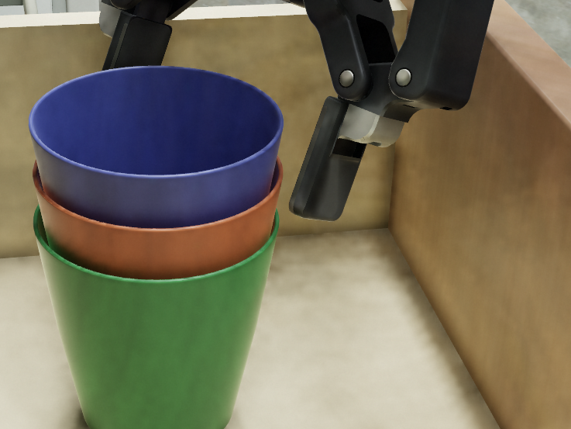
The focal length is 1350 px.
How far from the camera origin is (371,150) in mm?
563

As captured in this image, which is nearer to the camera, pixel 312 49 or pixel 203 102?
pixel 203 102

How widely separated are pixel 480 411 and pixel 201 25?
7.05 inches

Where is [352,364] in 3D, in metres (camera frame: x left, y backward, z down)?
(-0.025, -0.496, 0.055)

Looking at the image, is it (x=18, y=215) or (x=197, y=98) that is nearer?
(x=197, y=98)

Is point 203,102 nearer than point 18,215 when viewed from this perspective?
Yes

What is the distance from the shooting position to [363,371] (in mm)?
493

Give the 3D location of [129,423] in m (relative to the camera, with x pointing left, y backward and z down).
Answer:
(0.051, -0.438, 0.068)

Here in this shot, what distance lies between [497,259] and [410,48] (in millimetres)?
100

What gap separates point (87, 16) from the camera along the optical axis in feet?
1.687

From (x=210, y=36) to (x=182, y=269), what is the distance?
14.7 cm

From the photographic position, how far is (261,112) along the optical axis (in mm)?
436

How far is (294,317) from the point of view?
1.711 ft

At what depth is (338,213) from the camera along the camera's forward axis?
1.395ft

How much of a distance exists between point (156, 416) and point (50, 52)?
15.4cm

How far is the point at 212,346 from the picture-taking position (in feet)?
1.386

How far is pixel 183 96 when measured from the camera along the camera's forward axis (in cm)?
45.2

